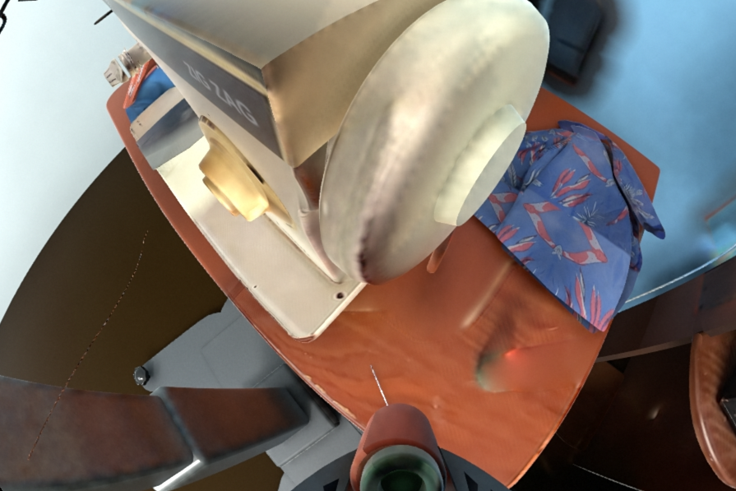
Q: lateral offset of the blue floral fabric located at [568, 198] from the end effector's fingertips. No need to be exact.
Right: 17 centimetres.
Report the distance the blue floral fabric located at [568, 198] lies ahead of the fingertips along the gripper's heading. No need to be exact.
Approximately 23 centimetres.
The blue floral fabric located at [568, 198] relative to the end effector axis, up/down, as seen from the wrist camera? No need to be exact.
Up: 8 centimetres.
